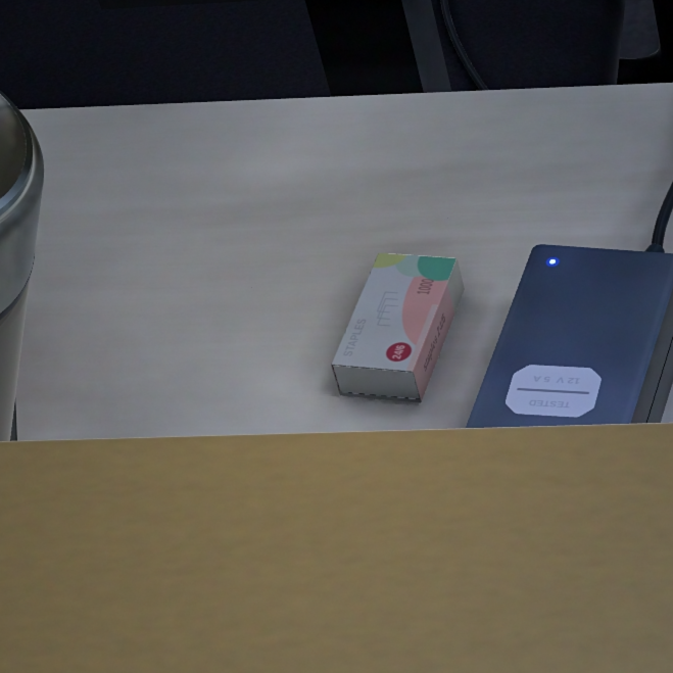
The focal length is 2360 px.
Estimate how far from the lens pixel (507, 320) is. Round it.
Answer:
0.78 meters, roughly.
Is the camera closer to pixel (249, 437) than to pixel (45, 149)?
Answer:
yes
Is it pixel (295, 52) or pixel (115, 265) that's closer to the camera?
Answer:
Pixel (115, 265) is nearer.
What is the depth value of pixel (589, 235)? Round it.
Answer:
0.86 meters.
Depth reading at pixel (299, 9)? Round it.
Answer:
Around 1.40 meters.
Tell me how far it is between pixel (299, 9) and pixel (507, 320). Round it.
Answer:
Around 0.65 meters, point to point.
